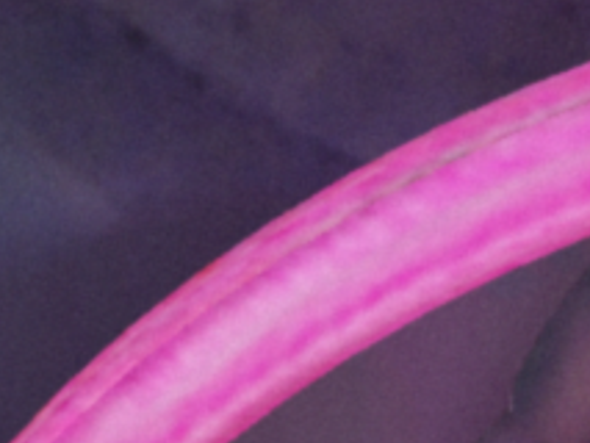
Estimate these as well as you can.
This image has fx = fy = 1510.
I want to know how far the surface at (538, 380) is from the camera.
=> Roughly 27.2cm.
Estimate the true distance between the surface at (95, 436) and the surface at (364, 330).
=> Roughly 3.5cm.
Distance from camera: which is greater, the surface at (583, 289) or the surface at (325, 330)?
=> The surface at (583, 289).
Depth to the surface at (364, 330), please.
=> Roughly 17.8cm.
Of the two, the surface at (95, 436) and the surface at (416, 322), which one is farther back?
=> The surface at (416, 322).
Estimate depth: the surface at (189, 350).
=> Roughly 17.8cm.
